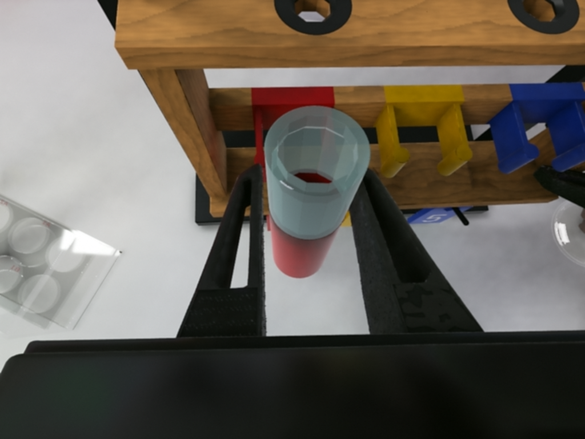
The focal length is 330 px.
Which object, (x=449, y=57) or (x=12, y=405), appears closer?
(x=12, y=405)

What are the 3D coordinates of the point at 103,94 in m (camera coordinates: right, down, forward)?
(-0.203, -0.135, 0.353)

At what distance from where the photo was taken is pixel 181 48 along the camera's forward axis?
0.079 m

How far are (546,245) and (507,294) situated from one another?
0.071 meters

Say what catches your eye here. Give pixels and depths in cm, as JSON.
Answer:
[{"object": "red-bottomed test tube", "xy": [328, 140], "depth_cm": 10.2}]

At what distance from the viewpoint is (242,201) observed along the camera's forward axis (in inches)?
4.26

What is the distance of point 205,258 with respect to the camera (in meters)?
0.316

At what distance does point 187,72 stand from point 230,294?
2.98 inches

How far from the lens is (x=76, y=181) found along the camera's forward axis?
328 millimetres

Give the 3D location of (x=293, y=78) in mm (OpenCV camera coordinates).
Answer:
(2, -160, 372)

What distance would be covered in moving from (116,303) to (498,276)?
36.8 centimetres

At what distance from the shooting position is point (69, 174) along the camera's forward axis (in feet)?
1.079

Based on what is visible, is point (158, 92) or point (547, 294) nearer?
point (158, 92)

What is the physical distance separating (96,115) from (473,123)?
35.3 cm

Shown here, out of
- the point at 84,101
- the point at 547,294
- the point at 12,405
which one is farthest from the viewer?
the point at 84,101

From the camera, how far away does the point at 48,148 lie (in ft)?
1.098

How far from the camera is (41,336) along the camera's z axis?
11.44 inches

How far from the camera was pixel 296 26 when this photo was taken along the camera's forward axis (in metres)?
0.081
